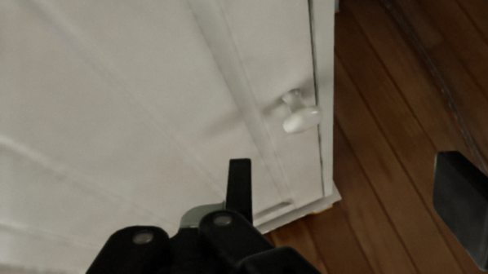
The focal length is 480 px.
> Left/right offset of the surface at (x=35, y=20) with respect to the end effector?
Maybe 4.4 inches to the left.
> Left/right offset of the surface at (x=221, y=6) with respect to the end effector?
Maybe 1.7 inches to the left.
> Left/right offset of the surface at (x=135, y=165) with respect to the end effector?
Maybe 4.3 inches to the left.
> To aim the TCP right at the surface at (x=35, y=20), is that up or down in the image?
The gripper should go up.
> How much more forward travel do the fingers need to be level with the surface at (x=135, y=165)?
Roughly 6.3 inches ahead of the tips.
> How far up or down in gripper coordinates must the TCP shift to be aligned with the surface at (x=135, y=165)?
The up/down move of the end effector in its own frame that lines it up with the surface at (x=135, y=165) is 2.6 inches down.
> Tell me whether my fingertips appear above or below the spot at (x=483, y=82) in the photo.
The fingertips appear below the spot at (x=483, y=82) in the photo.
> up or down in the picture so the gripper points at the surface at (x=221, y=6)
Shift up, then it points at the surface at (x=221, y=6).
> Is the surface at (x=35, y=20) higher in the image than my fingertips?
Yes.
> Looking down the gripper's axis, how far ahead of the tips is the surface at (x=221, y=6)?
2.3 inches in the pointing direction.
